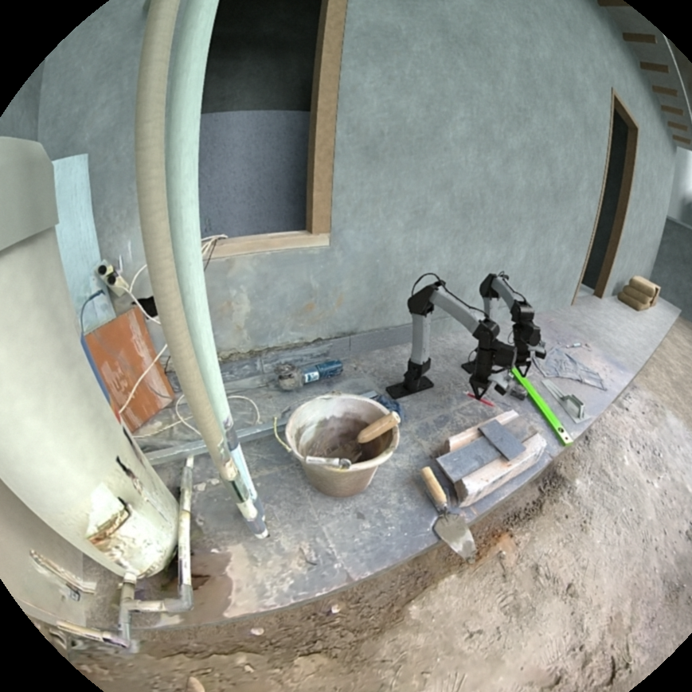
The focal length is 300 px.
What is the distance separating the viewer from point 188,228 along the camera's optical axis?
12.06 inches

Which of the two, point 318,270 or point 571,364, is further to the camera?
point 571,364

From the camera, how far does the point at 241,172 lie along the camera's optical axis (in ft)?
4.88

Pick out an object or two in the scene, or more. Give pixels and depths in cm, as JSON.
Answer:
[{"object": "blue angle grinder", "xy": [293, 377], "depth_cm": 111.0}, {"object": "long metal bar", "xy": [181, 452], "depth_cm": 75.6}, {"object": "short grey tile", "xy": [492, 435], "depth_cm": 83.2}, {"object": "trowel", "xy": [467, 549], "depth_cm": 59.8}, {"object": "long grey tile", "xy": [469, 459], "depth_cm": 77.0}, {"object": "pale broken block", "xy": [499, 471], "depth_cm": 73.5}]

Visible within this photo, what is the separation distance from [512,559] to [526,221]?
1667 millimetres

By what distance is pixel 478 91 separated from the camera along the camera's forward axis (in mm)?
887

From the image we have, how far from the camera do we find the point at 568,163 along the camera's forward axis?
129.0 cm

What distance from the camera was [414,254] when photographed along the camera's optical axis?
4.048ft

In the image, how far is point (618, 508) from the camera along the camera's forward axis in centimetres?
65.2

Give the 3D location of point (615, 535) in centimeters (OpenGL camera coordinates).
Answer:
(93.8, -67.9, -58.4)

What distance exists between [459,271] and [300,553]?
1.37 m

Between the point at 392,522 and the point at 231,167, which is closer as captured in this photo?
the point at 392,522

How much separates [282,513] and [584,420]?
1.25 metres

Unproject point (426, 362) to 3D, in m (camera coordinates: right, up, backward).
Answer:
(0.296, -0.062, -1.069)

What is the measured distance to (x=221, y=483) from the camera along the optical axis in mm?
771

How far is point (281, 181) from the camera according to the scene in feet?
5.29

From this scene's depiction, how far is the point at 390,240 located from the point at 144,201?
1041 mm

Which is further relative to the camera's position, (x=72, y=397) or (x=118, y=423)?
(x=118, y=423)
